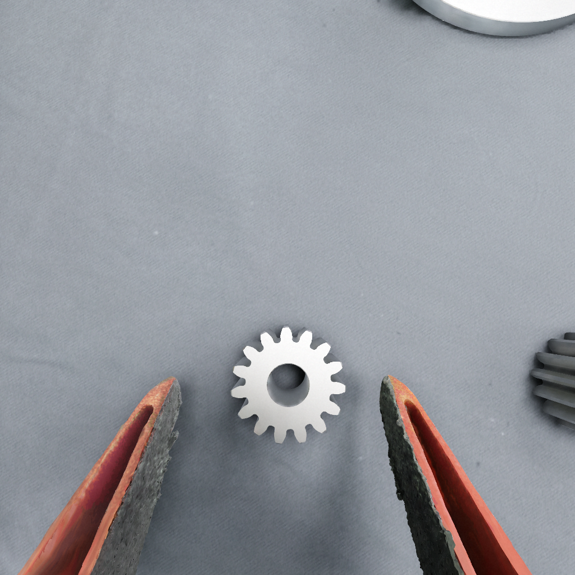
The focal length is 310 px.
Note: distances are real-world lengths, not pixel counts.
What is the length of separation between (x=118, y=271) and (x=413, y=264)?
0.446ft

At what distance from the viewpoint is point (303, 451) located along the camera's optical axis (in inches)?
5.31

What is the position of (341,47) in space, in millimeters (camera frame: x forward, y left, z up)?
(151, -27, 118)

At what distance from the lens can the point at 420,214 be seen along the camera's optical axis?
144 millimetres

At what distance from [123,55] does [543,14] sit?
201mm

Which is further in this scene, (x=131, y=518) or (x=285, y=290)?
(x=285, y=290)

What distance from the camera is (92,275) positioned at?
14.2 cm

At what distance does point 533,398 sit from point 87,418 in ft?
0.648

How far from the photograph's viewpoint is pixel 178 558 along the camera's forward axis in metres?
0.131

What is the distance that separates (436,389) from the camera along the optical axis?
0.137 m

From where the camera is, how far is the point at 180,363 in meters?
0.138

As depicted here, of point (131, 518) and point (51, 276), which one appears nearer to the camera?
point (131, 518)

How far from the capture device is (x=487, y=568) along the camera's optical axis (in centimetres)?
6.7

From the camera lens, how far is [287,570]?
0.429 feet

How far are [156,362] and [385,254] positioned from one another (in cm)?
11.5

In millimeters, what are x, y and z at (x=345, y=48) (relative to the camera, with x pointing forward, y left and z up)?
(151, -28, 117)
